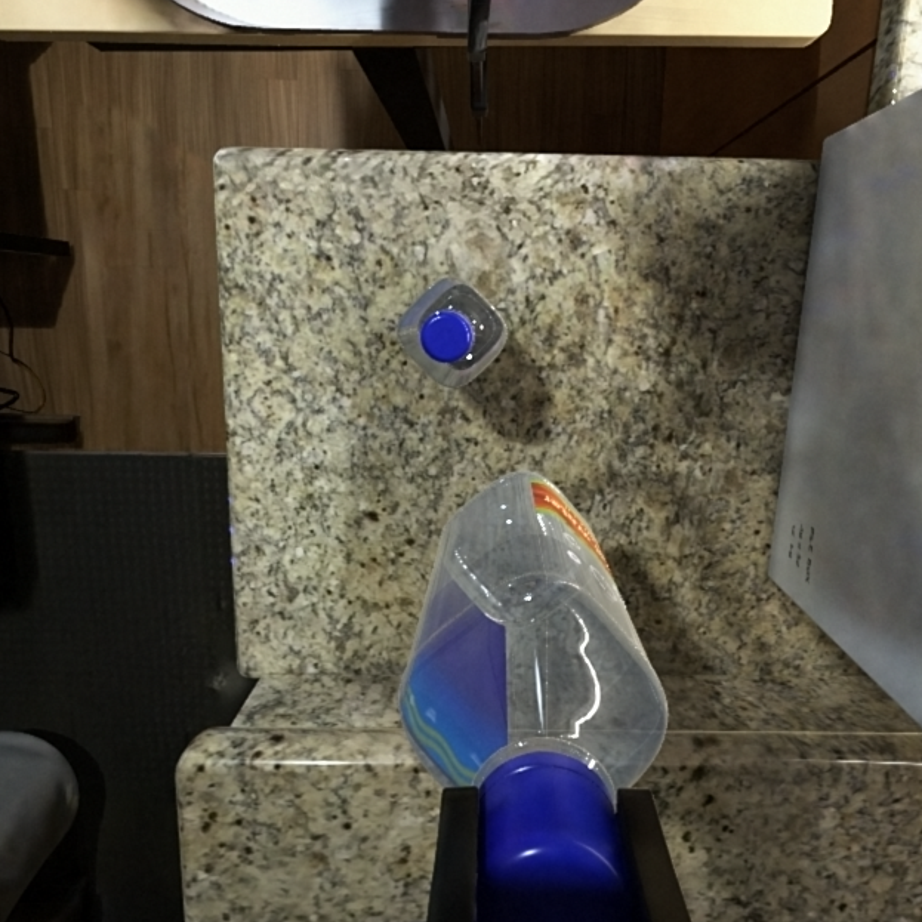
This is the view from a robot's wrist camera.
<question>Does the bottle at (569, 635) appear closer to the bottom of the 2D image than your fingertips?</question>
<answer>no</answer>
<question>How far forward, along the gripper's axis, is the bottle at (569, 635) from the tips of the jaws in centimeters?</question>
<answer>2.7</answer>
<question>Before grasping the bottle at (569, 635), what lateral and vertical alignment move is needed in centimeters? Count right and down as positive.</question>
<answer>[+0.8, -2.6]</answer>
